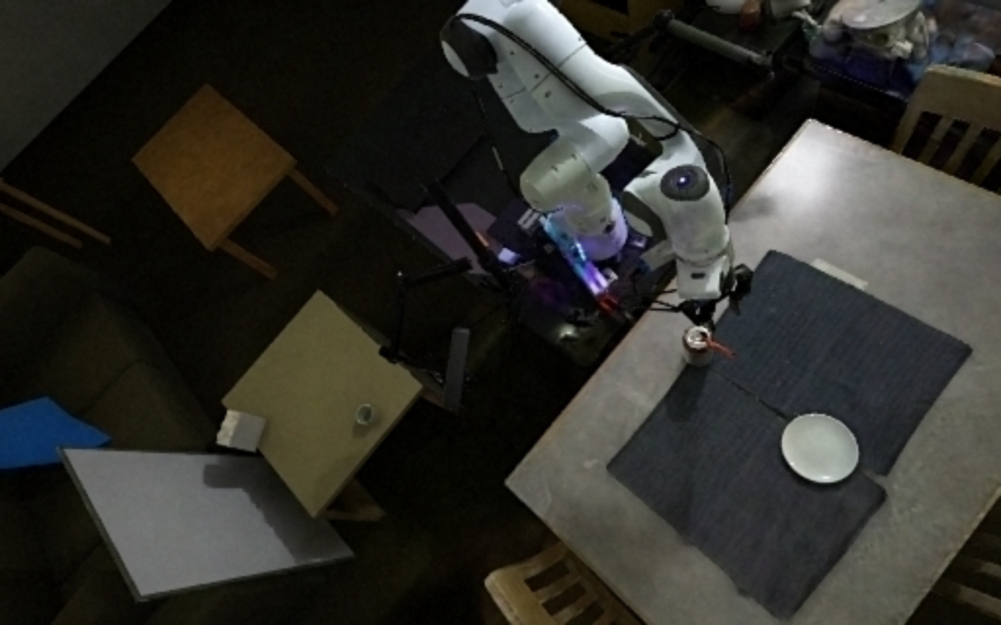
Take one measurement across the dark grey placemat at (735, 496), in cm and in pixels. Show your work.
Real size ≈ 29.0 cm
Edges: (696, 546), (781, 438)
Apparent size = sqrt((781 - 696)^2 + (546 - 438)^2) = 137 px
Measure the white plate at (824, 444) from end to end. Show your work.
Real size ≈ 13.8 cm
Edges: (820, 414), (820, 482)
Apparent size = 482 - 414 = 68 px
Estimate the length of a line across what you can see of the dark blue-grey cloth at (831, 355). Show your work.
Real size ≈ 33.3 cm
Edges: (792, 419), (870, 295)
Apparent size = sqrt((870 - 792)^2 + (419 - 295)^2) = 146 px
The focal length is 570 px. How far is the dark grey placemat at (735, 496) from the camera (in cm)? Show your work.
Distance from the camera = focal length * real size / apparent size = 570 * 29.0 / 137 = 120.7 cm
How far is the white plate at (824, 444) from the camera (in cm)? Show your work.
Distance from the camera = focal length * real size / apparent size = 570 * 13.8 / 68 = 115.7 cm
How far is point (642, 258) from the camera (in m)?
1.009
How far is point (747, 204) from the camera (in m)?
1.412
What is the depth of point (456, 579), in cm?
203.8
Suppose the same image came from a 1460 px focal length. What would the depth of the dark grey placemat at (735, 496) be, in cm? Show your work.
Distance from the camera = focal length * real size / apparent size = 1460 * 29.0 / 137 = 309.1 cm
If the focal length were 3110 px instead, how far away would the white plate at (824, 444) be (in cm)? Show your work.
Distance from the camera = focal length * real size / apparent size = 3110 * 13.8 / 68 = 631.1 cm
